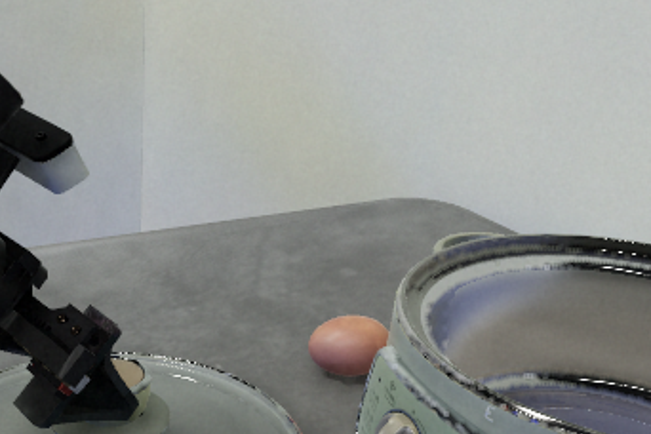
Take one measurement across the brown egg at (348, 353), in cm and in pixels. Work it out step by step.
Real size ~ 4.2 cm
Endpoints: (348, 316), (348, 376)
Apparent size = 376 - 316 = 60 px
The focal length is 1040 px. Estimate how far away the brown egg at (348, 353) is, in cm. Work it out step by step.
Distance from the camera = focal length * real size / apparent size = 1040 * 4.2 / 60 = 72.8 cm
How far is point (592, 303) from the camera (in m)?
0.621
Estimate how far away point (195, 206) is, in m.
1.583
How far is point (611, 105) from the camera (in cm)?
89.0
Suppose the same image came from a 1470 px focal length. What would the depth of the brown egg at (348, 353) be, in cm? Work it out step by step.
Distance from the camera = focal length * real size / apparent size = 1470 * 4.2 / 60 = 102.9 cm
